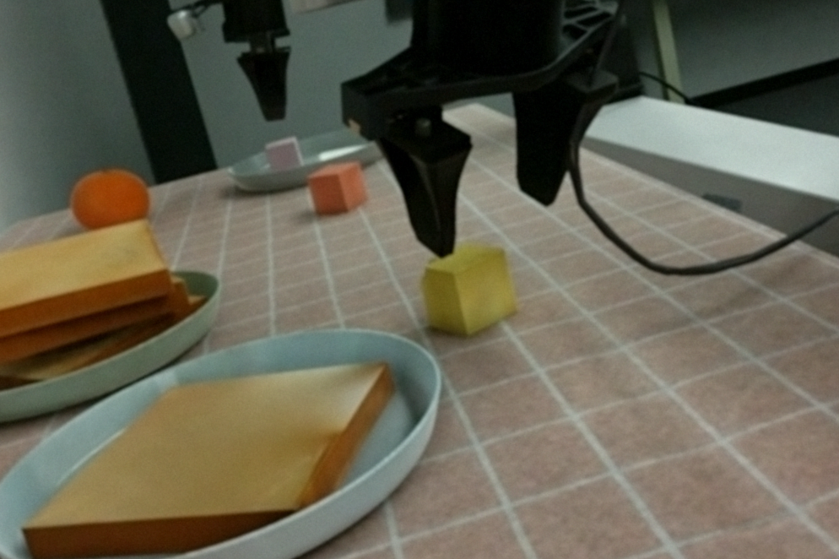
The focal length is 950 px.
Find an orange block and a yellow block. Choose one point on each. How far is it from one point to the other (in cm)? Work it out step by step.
Orange block: pixel (349, 184), depth ≈ 79.9 cm
Yellow block: pixel (467, 294), depth ≈ 46.9 cm
Gap in the image plane ≈ 10.5 cm
Depth gap = 79.9 - 46.9 = 33.0 cm
Total distance = √(gap in the image plane² + depth gap²) = √(10.5² + 33.0²) = 34.6 cm
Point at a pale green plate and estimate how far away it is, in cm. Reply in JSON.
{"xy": [137, 363], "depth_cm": 50.7}
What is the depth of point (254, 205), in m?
0.92
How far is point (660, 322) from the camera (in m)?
0.43
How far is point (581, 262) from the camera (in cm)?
54.0
